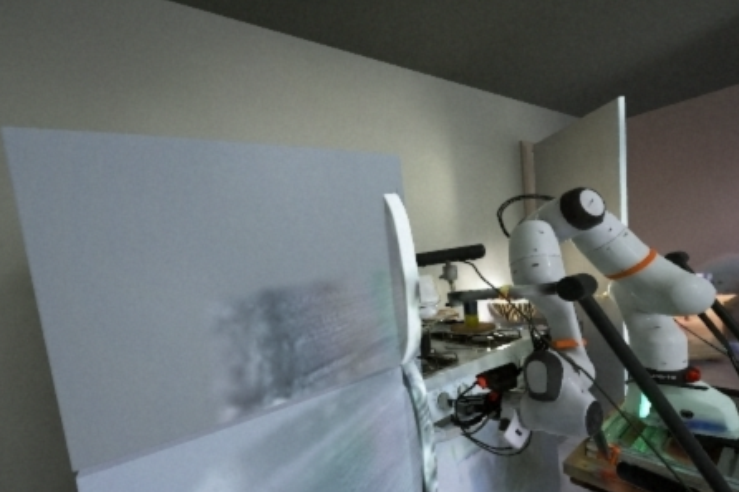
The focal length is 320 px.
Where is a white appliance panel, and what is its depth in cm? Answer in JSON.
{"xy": [318, 290], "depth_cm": 65.9}
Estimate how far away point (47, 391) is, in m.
1.09
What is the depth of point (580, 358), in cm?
71.8
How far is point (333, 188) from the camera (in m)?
0.67
